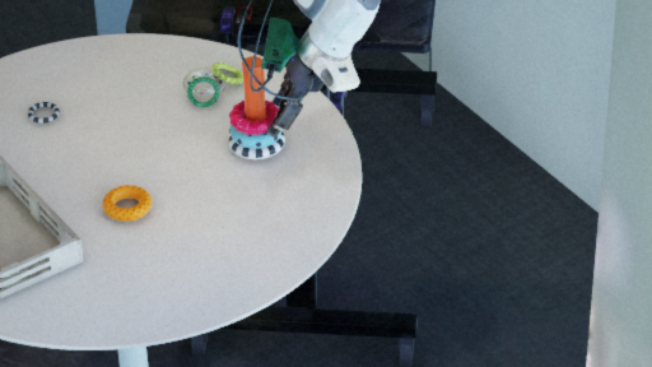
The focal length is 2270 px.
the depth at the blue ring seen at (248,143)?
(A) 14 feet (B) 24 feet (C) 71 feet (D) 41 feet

A

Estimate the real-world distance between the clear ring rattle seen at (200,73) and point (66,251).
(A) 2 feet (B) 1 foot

A

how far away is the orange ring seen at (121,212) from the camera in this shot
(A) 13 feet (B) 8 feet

A

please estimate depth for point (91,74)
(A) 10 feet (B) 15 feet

B

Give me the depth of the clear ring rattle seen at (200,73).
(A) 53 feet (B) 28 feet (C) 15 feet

C

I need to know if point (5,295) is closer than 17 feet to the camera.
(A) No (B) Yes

B

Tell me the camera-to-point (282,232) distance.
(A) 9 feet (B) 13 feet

B

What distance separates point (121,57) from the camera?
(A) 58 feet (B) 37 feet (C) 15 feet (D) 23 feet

C

